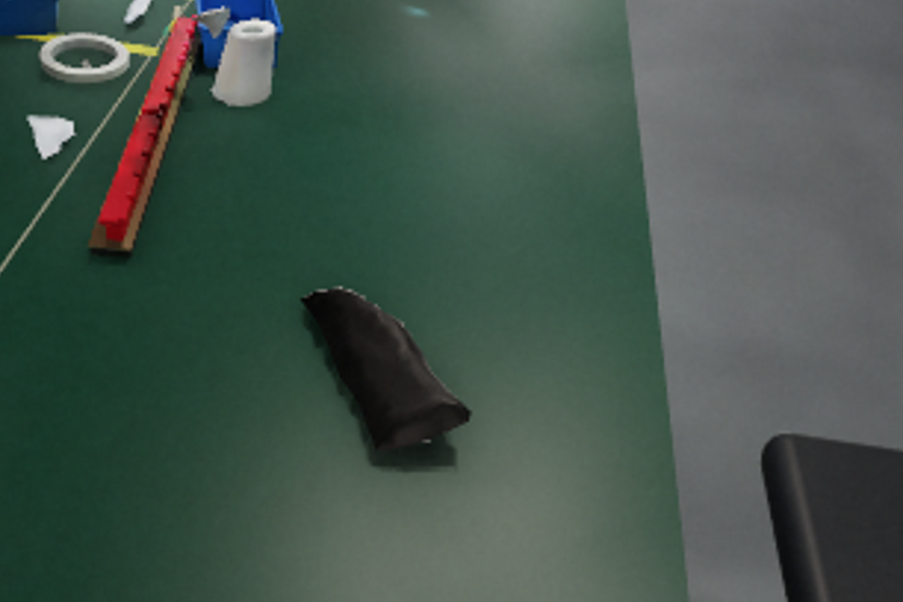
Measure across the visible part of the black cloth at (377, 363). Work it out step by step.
Physical size ≈ 6.8 cm
Endpoints: (342, 381), (415, 344)
Size in pixels = √((415 - 342)² + (381 - 344)²) = 82 px
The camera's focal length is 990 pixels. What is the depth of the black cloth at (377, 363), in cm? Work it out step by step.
Distance from the camera = focal length × physical size / size in pixels = 990 × 6.8 / 82 = 82.1 cm
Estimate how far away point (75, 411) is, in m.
0.78
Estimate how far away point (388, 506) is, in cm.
74.3
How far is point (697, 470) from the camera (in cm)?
181.6
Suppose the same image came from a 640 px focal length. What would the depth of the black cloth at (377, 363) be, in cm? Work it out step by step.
Distance from the camera = focal length × physical size / size in pixels = 640 × 6.8 / 82 = 53.1 cm
